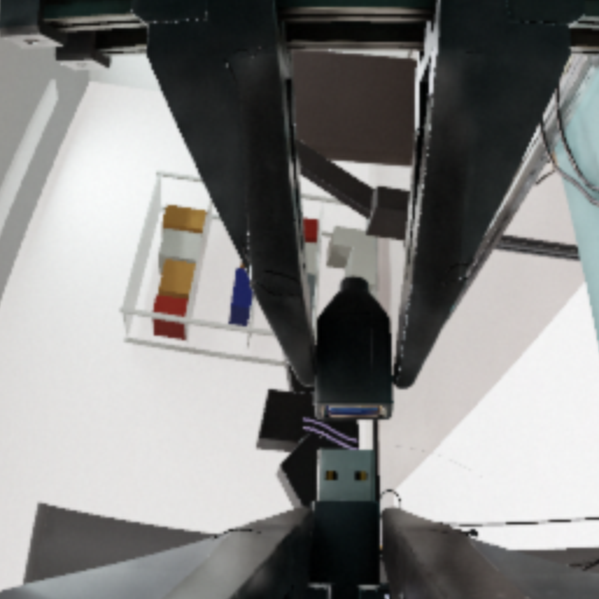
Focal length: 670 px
Q1. Report the depth value at the point at (115,15). Roughly is fine.
A1. It's roughly 13 cm from the lens.

Q2. Report the depth value at the point at (574,89). Roughly is fine.
A2. It's roughly 57 cm from the lens.

Q3. Report the depth value at the point at (208,106). Roughly is fine.
A3. It's roughly 12 cm from the lens.

Q4. Report the depth value at the dark grey usb connector at pixel (348,339). Roughly is fine.
A4. It's roughly 15 cm from the lens.

Q5. Report the depth value at the point at (509,110). Roughly is fine.
A5. It's roughly 12 cm from the lens.

Q6. Report the depth value at the point at (586,588). Roughly is fine.
A6. It's roughly 7 cm from the lens.

Q7. Find the depth of the point at (252,145). Roughly is fine.
A7. Its depth is about 12 cm.

Q8. Distance of the point at (346,353) from the lens? Roughly is fine.
A8. The camera is 15 cm from the point at (346,353).

